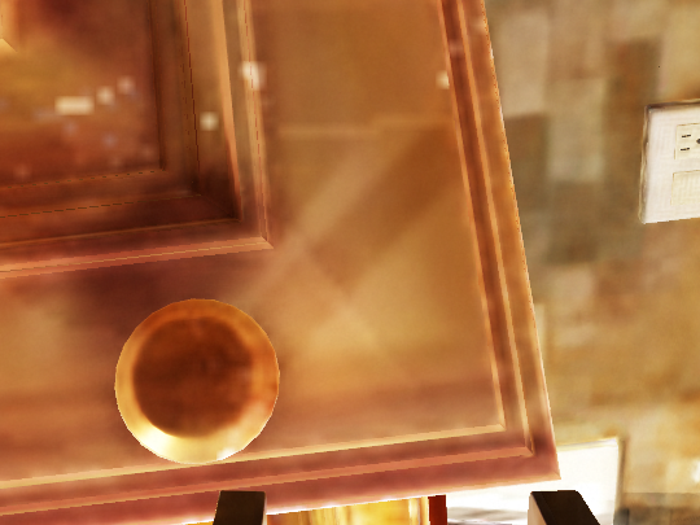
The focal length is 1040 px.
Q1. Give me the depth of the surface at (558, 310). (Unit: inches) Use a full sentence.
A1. The surface at (558, 310) sits 41.0 inches from the camera.

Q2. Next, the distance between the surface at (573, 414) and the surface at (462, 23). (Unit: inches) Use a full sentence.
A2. Between the surface at (573, 414) and the surface at (462, 23), the distance is 36.6 inches.

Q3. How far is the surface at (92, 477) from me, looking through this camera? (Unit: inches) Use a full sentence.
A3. The range from the camera to the surface at (92, 477) is 8.2 inches.

